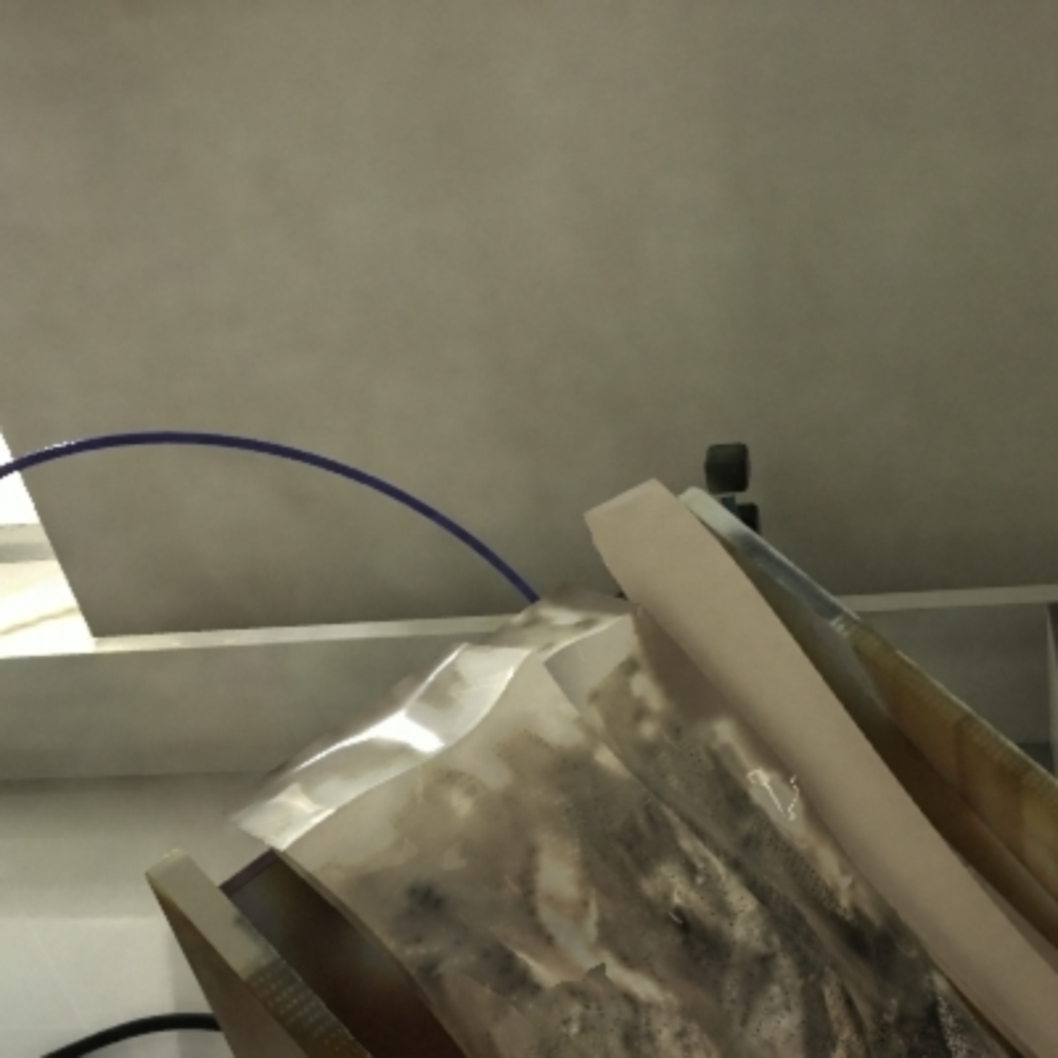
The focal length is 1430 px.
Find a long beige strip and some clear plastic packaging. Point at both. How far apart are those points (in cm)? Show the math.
Long beige strip: pixel (879, 821), depth ~ 34.0 cm
Clear plastic packaging: pixel (443, 794), depth ~ 30.3 cm
Gap across the image ~ 9.8 cm
Depth gap = 34.0 - 30.3 = 3.7 cm
Total distance = sqrt(gap across the image**2 + depth gap**2) = sqrt(9.8**2 + 3.7**2) = 10.5 cm
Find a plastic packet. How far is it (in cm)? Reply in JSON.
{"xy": [667, 755], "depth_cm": 33.2}
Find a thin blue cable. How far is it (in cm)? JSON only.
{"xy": [112, 440], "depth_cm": 67.1}
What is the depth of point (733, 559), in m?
0.37
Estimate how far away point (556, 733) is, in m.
0.32
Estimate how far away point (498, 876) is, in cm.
30.2
